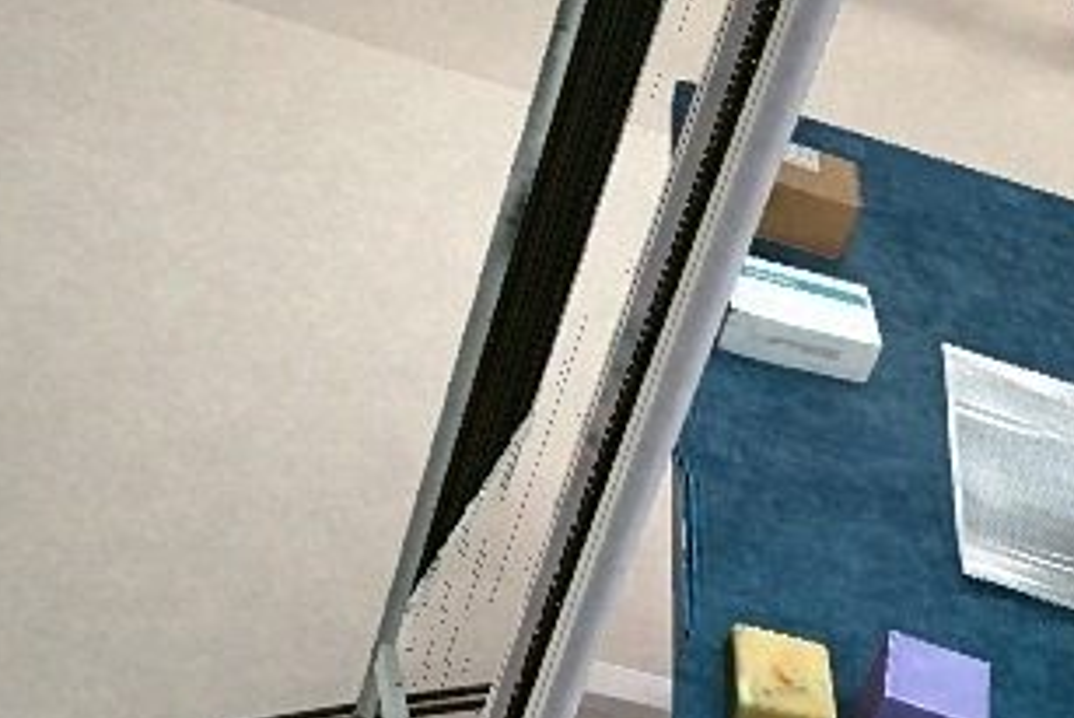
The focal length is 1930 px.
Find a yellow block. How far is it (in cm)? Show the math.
Pixel: (757, 677)
Edge pixels: (724, 675), (832, 696)
Apparent span = √((832 - 724)² + (696 - 675)²) = 110 px
True span ≈ 7.3 cm
Depth = focal length · true span / apparent span = 1930 · 7.3 / 110 = 128.1 cm
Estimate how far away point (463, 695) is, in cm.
226.1
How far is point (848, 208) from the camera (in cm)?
179.1
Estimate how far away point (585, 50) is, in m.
1.849
